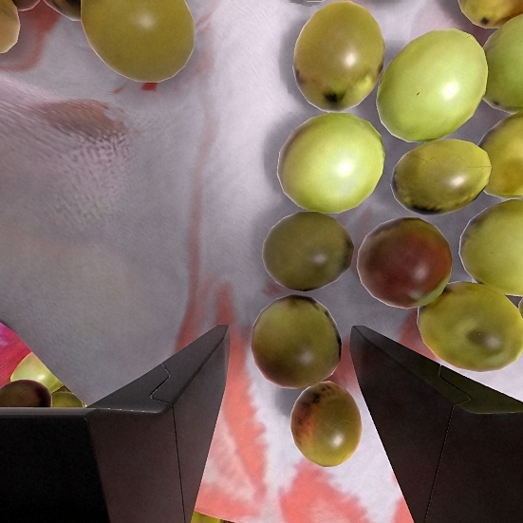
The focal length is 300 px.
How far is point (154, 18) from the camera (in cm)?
8.7
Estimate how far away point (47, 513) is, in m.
0.038
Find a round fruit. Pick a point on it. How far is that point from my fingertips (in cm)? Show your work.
Where the fingertips would meet: at (290, 339), depth ≈ 11.0 cm
Round fruit: at (292, 324), depth ≈ 9.4 cm
Ahead = object depth - fingertip depth = 9.4 - 11.0 = -1.6 cm
Right of the fingertips ≈ 0.0 cm
Down from the fingertips ≈ -0.8 cm
Straight-line distance = √(ahead² + right² + down²) = √((-1.6)² + 0.0² + (-0.8)²) = 1.8 cm
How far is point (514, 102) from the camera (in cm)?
10.6
